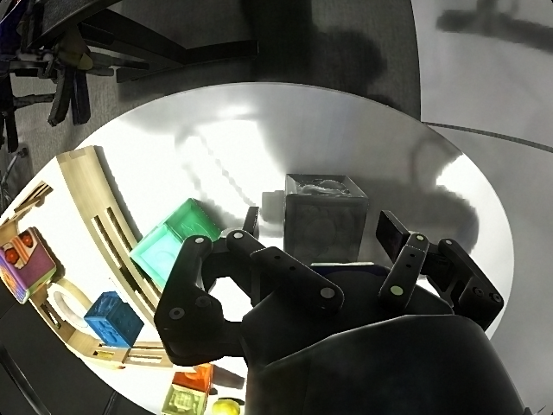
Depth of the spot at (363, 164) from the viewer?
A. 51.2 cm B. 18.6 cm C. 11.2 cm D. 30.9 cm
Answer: B.
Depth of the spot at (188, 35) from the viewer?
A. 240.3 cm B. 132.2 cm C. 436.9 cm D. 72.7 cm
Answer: D.
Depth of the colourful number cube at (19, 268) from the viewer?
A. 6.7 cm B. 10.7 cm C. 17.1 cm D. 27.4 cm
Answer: C.
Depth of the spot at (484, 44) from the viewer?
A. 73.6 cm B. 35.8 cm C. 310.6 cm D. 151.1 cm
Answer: B.
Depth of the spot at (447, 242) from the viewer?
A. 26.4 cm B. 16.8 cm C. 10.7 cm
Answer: C.
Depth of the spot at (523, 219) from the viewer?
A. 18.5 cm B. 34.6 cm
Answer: B.
